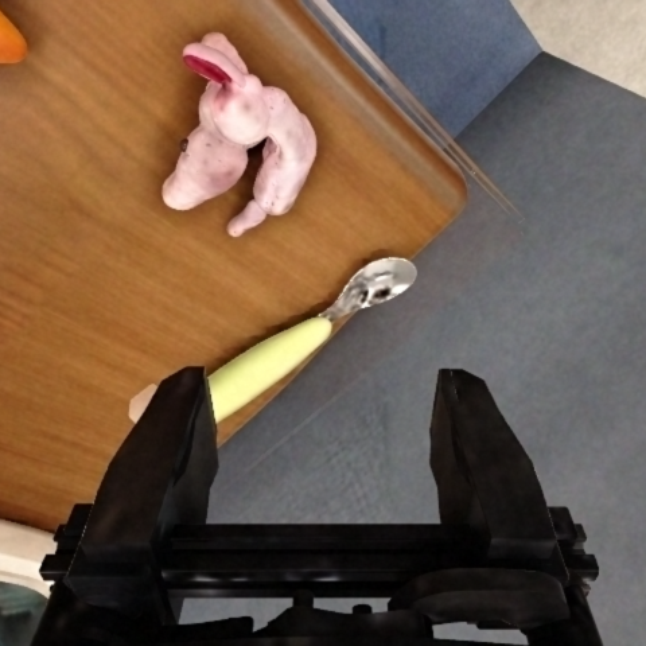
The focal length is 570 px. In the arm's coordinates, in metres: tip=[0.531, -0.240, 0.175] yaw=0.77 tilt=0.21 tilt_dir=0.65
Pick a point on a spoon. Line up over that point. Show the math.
Spoon: pixel (397, 271)
Spot straight below the gripper: (265, 198)
Gap right in the picture ≈ 0.062 m
Gap up in the picture ≈ -0.049 m
Picture right, in the arm's axes = (cos(yaw), sin(yaw)) = (cos(0.77), sin(0.77)) = (0.718, 0.696)
Picture up, in the arm's axes = (-sin(yaw), cos(yaw)) = (-0.696, 0.718)
Move = gap right × picture right + gap up × picture up = 0.062 × (0.718, 0.696) + (-0.049) × (-0.696, 0.718) = (0.079, 0.008) m
New position = tip + move = (0.531, -0.240) + (0.079, 0.008) = (0.610, -0.232) m
Length of the move = √(0.079² + 0.008²) = 0.079 m
Lined up to begin with (within 0.02 m)? 0.079 ≥ 0.02, so no
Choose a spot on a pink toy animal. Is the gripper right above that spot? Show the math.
Pink toy animal: pixel (236, 109)
Spot straight below the gripper: (265, 198)
Gap right in the picture ≈ -0.009 m
Gap up in the picture ≈ 0.039 m
Picture right, in the arm's axes = (cos(yaw), sin(yaw)) = (cos(0.77), sin(0.77)) = (0.718, 0.696)
Picture up, in the arm's axes = (-sin(yaw), cos(yaw)) = (-0.696, 0.718)
Move = gap right × picture right + gap up × picture up = -0.009 × (0.718, 0.696) + 0.039 × (-0.696, 0.718) = (-0.034, 0.022) m
New position = tip + move = (0.531, -0.240) + (-0.034, 0.022) = (0.497, -0.218) m
Length of the move = √((-0.034)² + 0.022²) = 0.040 m
Lined up (within 0.02 m)? 0.040 ≥ 0.02, so no
